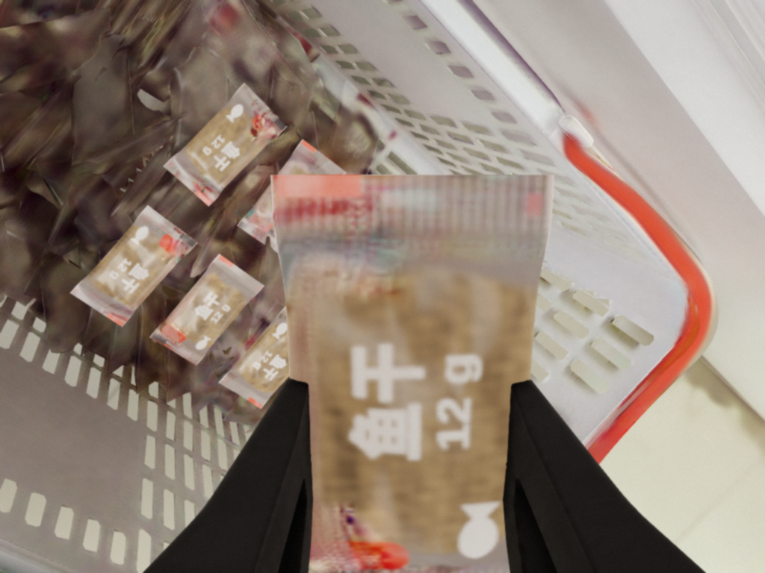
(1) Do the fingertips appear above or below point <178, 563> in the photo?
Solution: above
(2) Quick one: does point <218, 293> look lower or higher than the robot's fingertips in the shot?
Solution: higher
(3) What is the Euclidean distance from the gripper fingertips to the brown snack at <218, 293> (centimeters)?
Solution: approx. 38.4 cm
